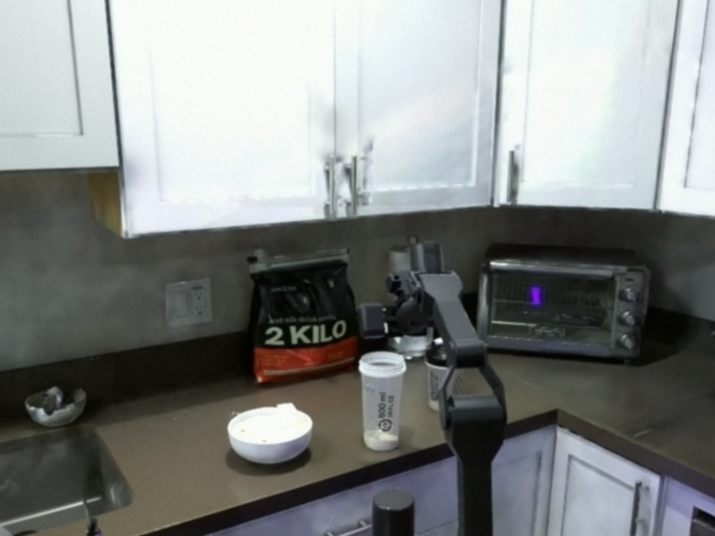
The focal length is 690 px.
measured distance the cabinet door near (203, 114) to the white bowl near (260, 451): 0.66m
distance from camera to the white bowl near (260, 451): 1.27m
closest between the cabinet door near (203, 114) and the toaster oven near (542, 305): The cabinet door
distance from pixel (477, 444) to the toaster oven near (542, 305): 1.07m
foreground pick, pixel (586, 121) vs pixel (477, 444): Pixel (477, 444)
which nearer pixel (584, 503) vs pixel (106, 77): Pixel (106, 77)
pixel (698, 493) depth estimate: 1.34m
farther target (pixel (268, 45), pixel (57, 91)): Pixel (268, 45)
